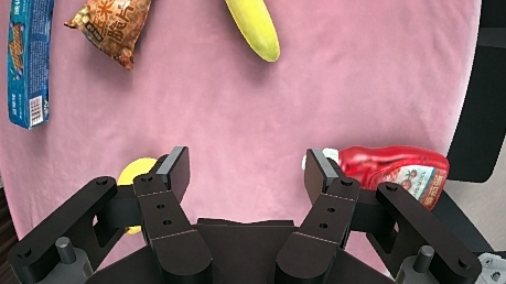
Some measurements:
Q1. gap between jaw tips and the blue cookie box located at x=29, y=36?
A. 161 millimetres B. 76 millimetres C. 719 millimetres D. 340 millimetres
A1. D

Q2. how far point x=292, y=122 from gripper fingers
A. 907 millimetres B. 295 millimetres C. 168 millimetres D. 517 millimetres
A2. C

Q3. Where do I need to move, side to side and up and down, to be pointing at point x=132, y=62?
A. 131 millimetres to the left and 46 millimetres up B. 131 millimetres to the left and 46 millimetres down C. 131 millimetres to the right and 46 millimetres down D. 131 millimetres to the right and 46 millimetres up
A3. A

